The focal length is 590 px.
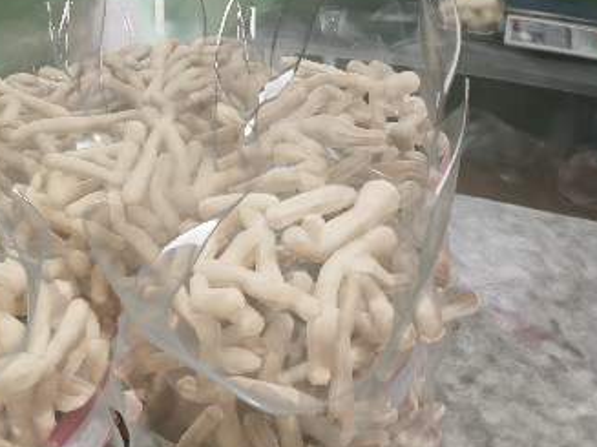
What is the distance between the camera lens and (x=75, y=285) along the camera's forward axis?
13.56 inches

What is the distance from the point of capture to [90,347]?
0.305 meters

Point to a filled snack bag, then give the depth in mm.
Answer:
(296,395), 181 mm

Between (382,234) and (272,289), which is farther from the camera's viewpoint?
(382,234)

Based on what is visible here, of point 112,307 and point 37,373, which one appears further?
point 112,307

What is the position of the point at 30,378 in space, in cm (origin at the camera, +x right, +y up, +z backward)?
(-12.4, -7.5, -25.3)

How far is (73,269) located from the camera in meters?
0.332

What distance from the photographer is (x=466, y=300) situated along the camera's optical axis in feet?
1.023

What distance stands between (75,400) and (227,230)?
4.95 inches

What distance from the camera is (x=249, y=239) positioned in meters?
0.299

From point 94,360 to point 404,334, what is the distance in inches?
6.51

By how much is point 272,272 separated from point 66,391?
0.123 meters

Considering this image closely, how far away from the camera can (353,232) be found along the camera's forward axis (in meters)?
0.304

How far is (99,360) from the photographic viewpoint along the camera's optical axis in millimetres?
306

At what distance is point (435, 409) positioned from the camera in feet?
1.127

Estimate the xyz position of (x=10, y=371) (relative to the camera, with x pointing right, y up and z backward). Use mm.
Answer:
(-129, -70, -243)

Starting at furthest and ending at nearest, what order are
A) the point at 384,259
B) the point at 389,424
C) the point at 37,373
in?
the point at 384,259 → the point at 389,424 → the point at 37,373

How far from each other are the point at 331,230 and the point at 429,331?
7.0 cm
